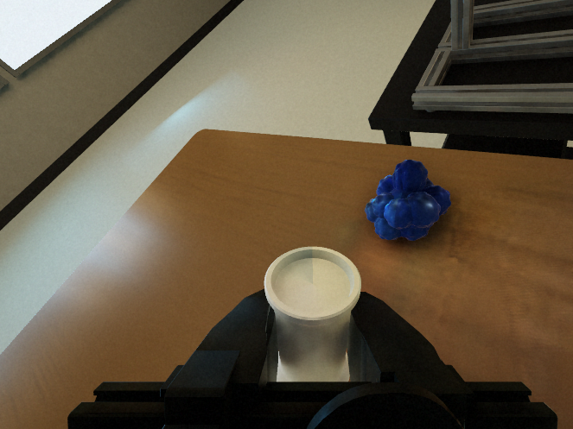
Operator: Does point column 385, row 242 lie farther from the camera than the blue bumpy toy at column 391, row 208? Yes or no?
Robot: yes
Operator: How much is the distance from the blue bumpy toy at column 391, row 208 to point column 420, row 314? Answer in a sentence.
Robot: The estimated distance from point column 420, row 314 to the blue bumpy toy at column 391, row 208 is 5.7 cm.
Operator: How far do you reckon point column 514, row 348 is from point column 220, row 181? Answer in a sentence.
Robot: The distance of point column 514, row 348 from point column 220, row 181 is about 25.6 cm.
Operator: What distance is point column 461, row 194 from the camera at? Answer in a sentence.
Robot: The depth of point column 461, row 194 is 16.4 cm.
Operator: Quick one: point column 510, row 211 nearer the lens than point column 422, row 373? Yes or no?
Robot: no
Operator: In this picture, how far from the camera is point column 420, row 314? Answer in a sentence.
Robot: The camera sees point column 420, row 314 at a depth of 14.2 cm.
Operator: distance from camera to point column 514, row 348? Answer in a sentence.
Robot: The distance between the camera and point column 514, row 348 comes out to 11.7 cm.
